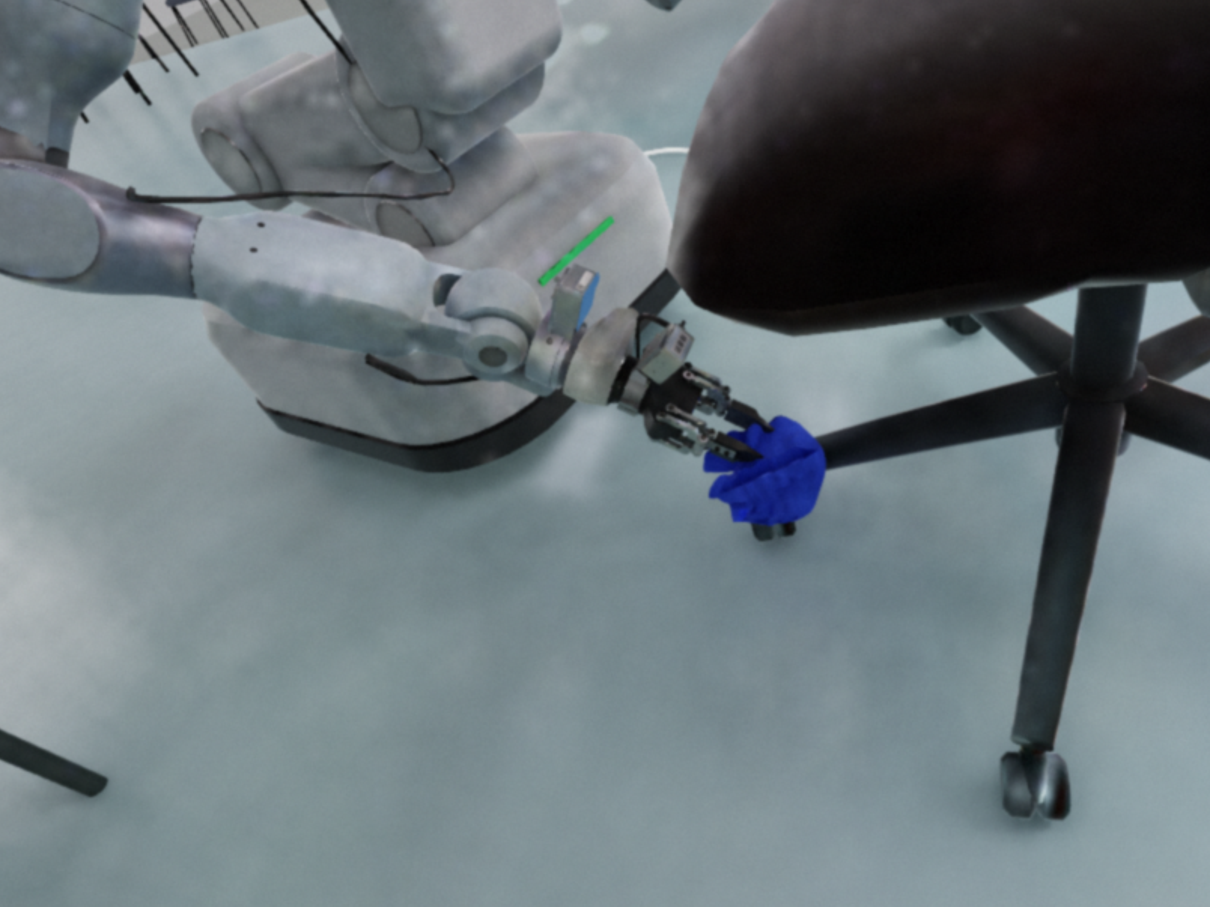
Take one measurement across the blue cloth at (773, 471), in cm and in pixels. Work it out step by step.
Physical size ≈ 12.1 cm
Endpoints: (709, 492), (824, 456)
Apparent size = √((824 - 709)² + (492 - 456)²) = 121 px
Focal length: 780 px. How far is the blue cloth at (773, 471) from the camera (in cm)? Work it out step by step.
Distance from the camera = focal length · physical size / apparent size = 780 · 12.1 / 121 = 78.0 cm
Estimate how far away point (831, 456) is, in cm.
78.9
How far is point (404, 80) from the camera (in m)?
0.80
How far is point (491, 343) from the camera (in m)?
0.73
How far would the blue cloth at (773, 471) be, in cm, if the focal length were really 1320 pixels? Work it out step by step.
Distance from the camera = focal length · physical size / apparent size = 1320 · 12.1 / 121 = 132.0 cm
